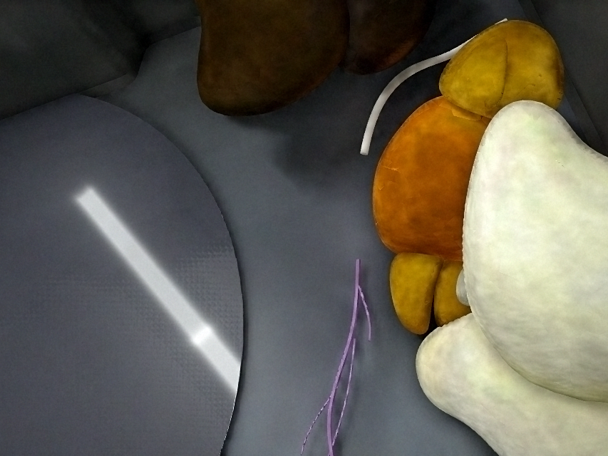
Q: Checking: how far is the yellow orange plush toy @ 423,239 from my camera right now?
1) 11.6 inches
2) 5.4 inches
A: 2
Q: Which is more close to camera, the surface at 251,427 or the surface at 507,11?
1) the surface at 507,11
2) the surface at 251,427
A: 2
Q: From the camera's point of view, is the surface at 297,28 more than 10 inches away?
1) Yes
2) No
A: 2
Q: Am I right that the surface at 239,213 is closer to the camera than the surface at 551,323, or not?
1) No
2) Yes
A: 1
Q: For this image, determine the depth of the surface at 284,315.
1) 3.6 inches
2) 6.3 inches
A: 2
